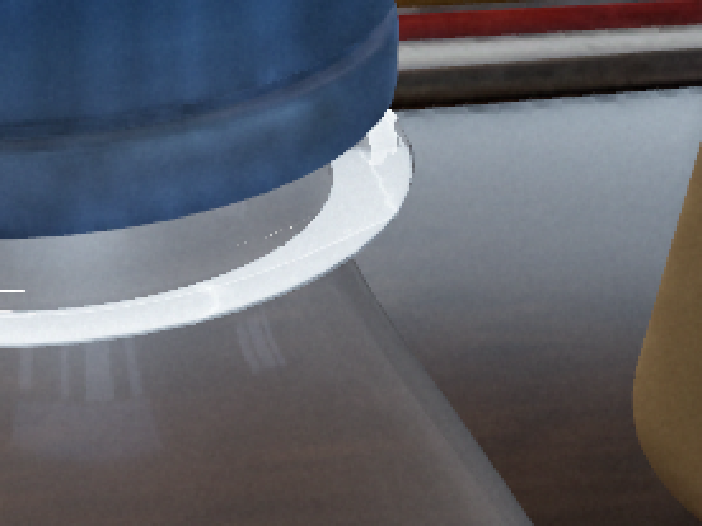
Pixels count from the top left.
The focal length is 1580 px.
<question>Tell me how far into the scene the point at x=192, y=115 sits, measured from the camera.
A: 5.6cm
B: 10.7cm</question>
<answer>A</answer>
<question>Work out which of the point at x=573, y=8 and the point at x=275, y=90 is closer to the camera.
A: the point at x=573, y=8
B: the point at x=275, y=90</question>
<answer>B</answer>
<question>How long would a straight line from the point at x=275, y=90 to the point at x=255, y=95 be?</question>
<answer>0.1cm</answer>
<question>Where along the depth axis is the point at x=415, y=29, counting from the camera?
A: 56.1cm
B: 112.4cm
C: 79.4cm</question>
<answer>A</answer>
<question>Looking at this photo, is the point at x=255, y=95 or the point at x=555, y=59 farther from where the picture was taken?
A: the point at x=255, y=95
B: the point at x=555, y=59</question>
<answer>B</answer>
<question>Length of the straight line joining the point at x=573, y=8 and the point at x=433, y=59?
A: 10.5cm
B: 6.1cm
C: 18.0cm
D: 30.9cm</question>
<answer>B</answer>
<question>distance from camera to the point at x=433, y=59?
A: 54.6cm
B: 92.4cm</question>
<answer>A</answer>
